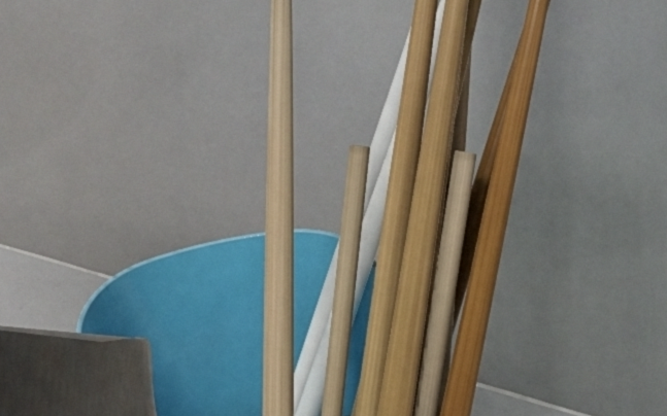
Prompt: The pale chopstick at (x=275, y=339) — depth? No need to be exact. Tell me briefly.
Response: I'd say 9 in.

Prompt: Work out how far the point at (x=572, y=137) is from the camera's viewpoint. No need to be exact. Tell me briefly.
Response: Looks like 14 in.

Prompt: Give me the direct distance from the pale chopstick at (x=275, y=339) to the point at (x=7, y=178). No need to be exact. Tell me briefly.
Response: About 13 in, straight-line.

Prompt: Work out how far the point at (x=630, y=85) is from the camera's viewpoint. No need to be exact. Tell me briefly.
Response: Roughly 13 in.

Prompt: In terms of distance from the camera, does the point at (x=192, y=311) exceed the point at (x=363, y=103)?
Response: no

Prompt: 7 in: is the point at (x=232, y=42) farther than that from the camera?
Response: yes

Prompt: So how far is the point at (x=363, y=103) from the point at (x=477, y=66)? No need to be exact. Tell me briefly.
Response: Roughly 2 in.

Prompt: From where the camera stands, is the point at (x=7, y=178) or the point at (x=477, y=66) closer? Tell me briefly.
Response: Closer: the point at (x=477, y=66)

